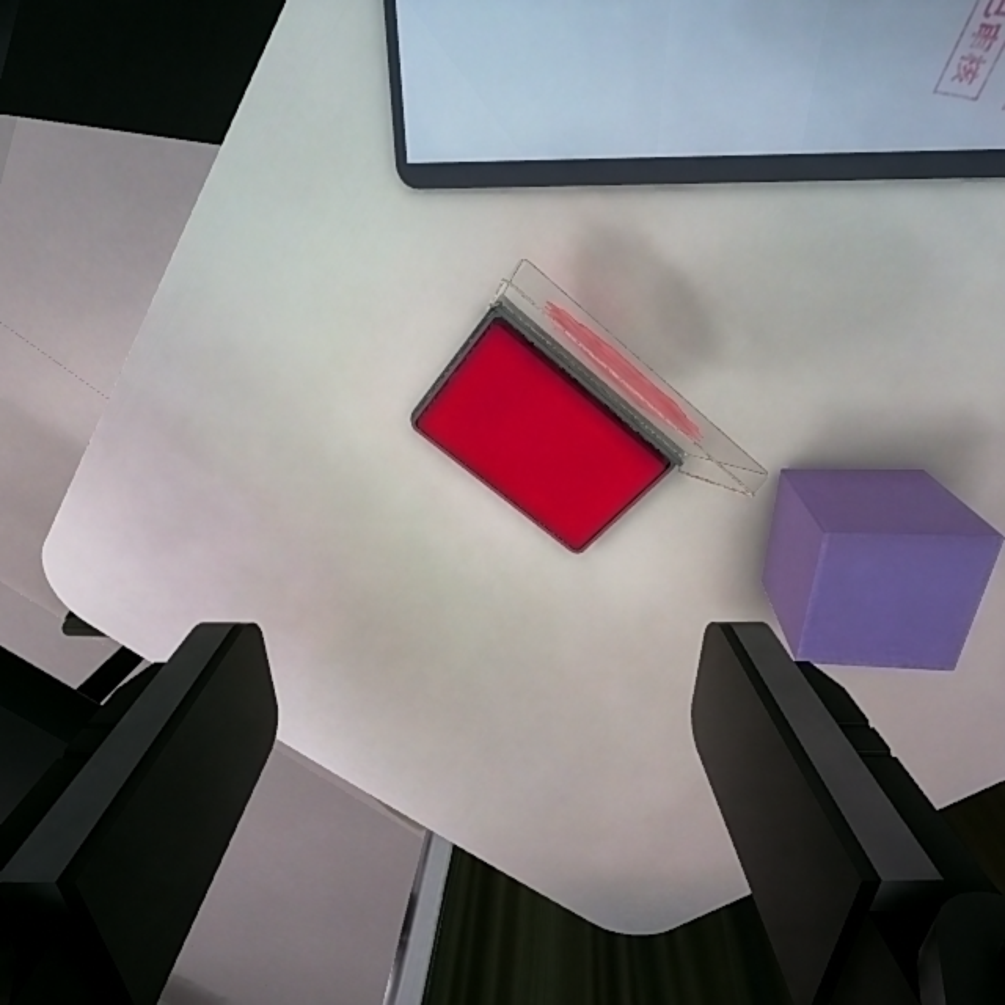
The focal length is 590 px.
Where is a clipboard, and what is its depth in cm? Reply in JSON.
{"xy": [850, 165], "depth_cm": 23.5}
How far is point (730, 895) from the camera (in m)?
0.462
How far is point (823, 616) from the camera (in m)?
0.258
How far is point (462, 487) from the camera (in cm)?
33.0
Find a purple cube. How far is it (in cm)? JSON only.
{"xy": [897, 575], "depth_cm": 24.5}
